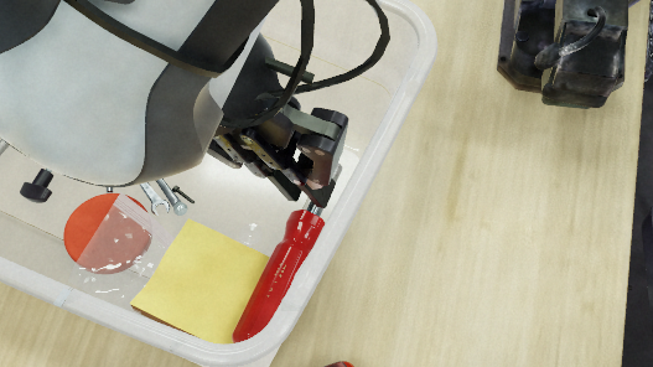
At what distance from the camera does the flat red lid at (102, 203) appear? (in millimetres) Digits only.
625
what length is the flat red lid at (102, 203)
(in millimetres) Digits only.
49
